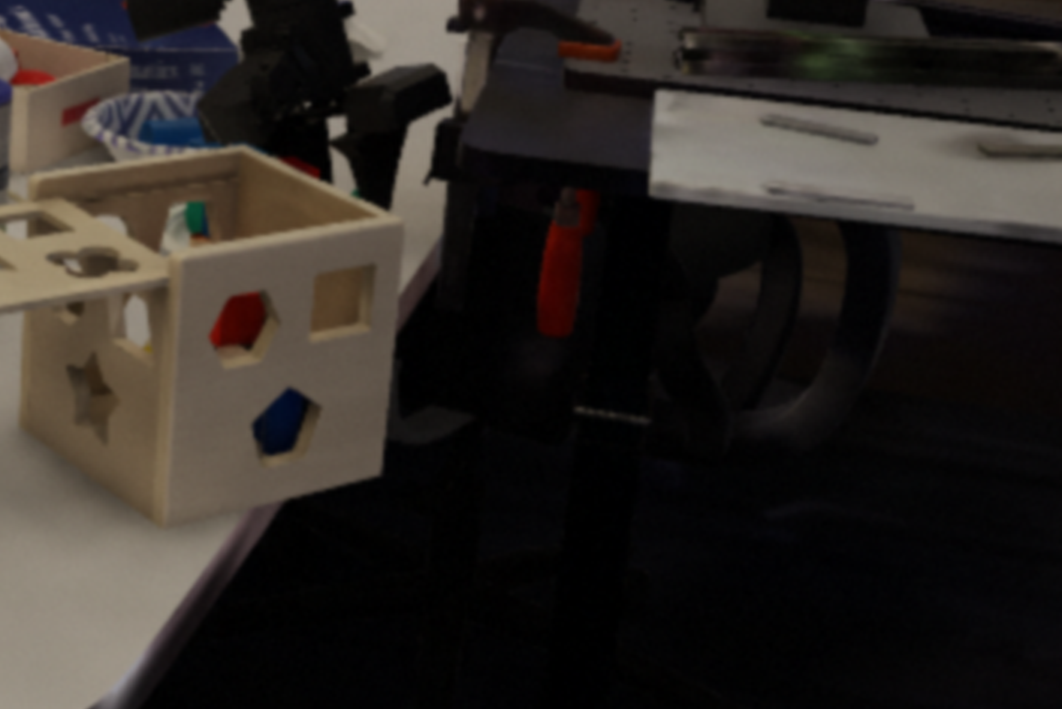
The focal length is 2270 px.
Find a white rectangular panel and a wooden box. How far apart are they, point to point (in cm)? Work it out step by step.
White rectangular panel: at (858, 146), depth ≈ 127.9 cm
Wooden box: at (300, 239), depth ≈ 110.6 cm
Offset across the image ≈ 32.6 cm
Depth offset = 127.9 − 110.6 = 17.3 cm
Total distance = √(offset across the image² + depth offset²) = √(32.6² + 17.3²) = 36.9 cm
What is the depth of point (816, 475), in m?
3.07
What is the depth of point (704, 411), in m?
2.02
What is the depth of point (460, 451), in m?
2.16
